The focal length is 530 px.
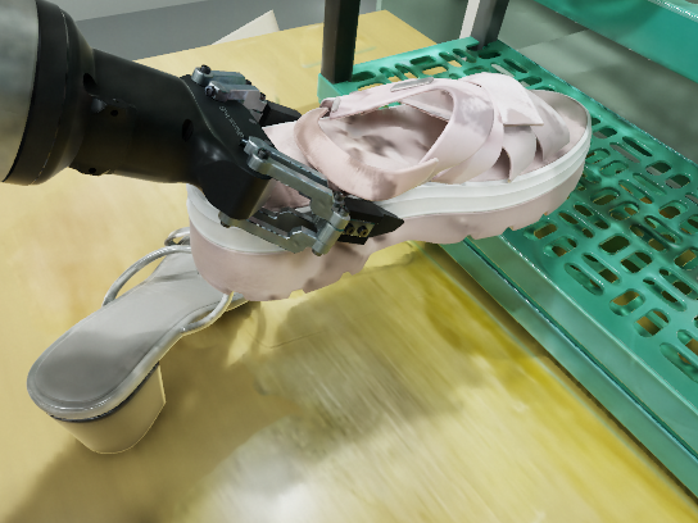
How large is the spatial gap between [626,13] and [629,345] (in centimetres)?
20.4

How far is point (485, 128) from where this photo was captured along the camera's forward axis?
269 millimetres

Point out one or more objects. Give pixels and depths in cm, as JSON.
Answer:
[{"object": "grey heeled sandal", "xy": [110, 401], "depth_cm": 28.9}, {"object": "green shoe rack", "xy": [649, 21], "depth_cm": 25.3}]

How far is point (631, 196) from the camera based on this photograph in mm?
451

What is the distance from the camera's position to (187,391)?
37.5cm

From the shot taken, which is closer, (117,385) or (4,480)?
(117,385)

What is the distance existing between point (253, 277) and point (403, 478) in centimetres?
16.9

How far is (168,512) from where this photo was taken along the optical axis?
0.322m

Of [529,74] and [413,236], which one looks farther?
[529,74]

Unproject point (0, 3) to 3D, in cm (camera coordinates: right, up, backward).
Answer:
(-11.1, 8.3, -17.1)

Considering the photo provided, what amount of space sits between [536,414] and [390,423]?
109mm

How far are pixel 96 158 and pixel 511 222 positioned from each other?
0.809 feet

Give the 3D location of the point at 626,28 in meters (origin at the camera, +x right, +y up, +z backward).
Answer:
(0.141, 0.118, -0.263)

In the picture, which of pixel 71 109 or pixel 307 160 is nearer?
pixel 71 109

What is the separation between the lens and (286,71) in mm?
682

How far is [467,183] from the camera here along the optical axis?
0.316 metres

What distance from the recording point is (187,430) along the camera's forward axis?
0.356m

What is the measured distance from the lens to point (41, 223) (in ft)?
1.538
